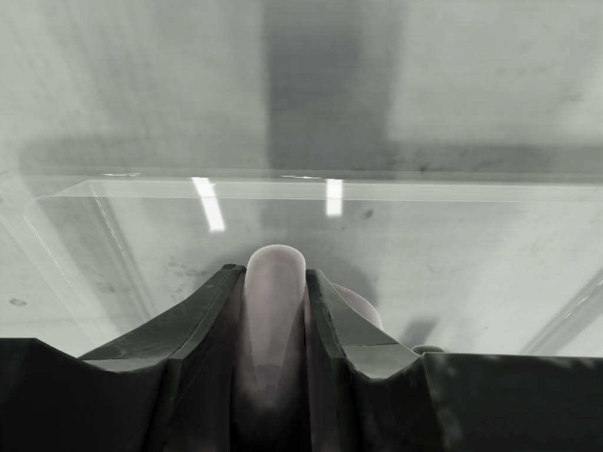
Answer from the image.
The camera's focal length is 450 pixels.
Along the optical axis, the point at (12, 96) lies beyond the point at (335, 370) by 47 millimeters.
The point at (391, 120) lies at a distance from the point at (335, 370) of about 81 millimeters.
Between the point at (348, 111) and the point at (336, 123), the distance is 5 millimeters.
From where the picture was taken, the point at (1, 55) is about 115 millimeters away.
